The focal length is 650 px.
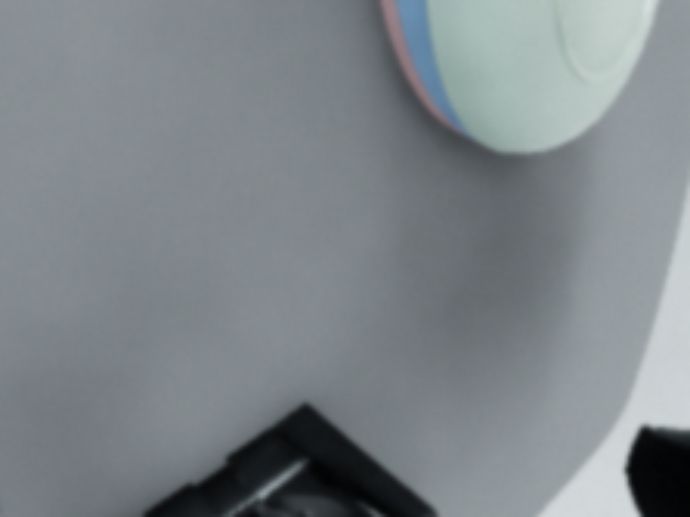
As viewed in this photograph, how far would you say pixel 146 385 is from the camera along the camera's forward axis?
0.21 meters

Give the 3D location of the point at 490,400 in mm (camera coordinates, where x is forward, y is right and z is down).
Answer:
(411, 96, 94)

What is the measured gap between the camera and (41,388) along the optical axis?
18.1cm

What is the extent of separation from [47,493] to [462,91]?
20.2cm

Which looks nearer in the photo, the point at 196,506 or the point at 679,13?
the point at 196,506

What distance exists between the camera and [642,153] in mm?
442

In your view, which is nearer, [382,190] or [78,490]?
[78,490]

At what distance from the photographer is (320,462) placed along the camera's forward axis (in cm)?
24.9

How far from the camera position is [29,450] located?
7.34 inches

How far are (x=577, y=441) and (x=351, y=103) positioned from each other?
20.87 inches

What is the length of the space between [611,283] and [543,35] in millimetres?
335

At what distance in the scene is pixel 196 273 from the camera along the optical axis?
0.670ft

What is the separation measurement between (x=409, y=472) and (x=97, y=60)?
0.997ft

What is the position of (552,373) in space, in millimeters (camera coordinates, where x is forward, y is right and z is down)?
(475, 159, 89)

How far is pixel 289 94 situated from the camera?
200 millimetres

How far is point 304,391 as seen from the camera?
269 millimetres

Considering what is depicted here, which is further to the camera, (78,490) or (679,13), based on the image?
(679,13)

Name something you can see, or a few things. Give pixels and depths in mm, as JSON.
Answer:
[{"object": "pink plate", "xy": [400, 44], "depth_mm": 220}]
